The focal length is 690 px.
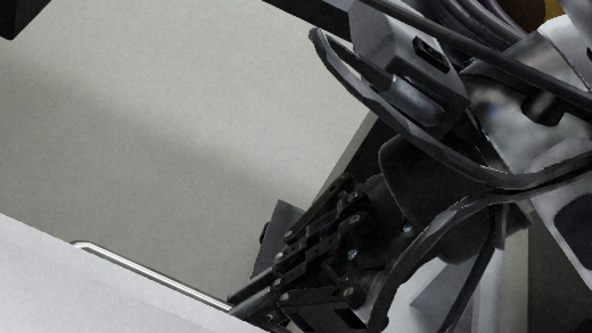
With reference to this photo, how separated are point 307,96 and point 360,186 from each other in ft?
4.799

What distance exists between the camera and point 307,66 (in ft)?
6.388

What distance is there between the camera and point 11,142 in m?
1.433

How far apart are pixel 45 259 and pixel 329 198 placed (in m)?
0.182

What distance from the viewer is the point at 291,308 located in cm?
35.1

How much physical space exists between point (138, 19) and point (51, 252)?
1.582 m

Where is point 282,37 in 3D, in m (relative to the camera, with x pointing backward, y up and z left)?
(-1.993, 0.371, 0.040)

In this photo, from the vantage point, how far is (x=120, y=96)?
162.5cm

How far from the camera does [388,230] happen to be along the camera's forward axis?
0.347m

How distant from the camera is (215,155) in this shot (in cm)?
161.0

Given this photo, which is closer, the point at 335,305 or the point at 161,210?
the point at 335,305

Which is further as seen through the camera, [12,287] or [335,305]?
[335,305]

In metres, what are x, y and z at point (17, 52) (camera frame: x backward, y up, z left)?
(-1.601, 0.266, 0.648)

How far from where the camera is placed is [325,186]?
983 mm

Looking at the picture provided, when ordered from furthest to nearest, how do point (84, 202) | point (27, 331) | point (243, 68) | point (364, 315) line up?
point (243, 68) > point (84, 202) > point (364, 315) > point (27, 331)

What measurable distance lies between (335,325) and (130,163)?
4.035ft

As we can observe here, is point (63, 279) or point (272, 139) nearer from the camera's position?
point (63, 279)

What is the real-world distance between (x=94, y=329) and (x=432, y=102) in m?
0.159

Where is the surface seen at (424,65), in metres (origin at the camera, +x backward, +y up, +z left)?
(-0.267, 0.039, -0.049)

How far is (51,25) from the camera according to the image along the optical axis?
1.695 meters

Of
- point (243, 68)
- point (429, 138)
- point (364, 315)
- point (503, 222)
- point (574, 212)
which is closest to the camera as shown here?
point (429, 138)

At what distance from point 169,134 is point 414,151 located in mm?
1314

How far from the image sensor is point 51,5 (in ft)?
5.712
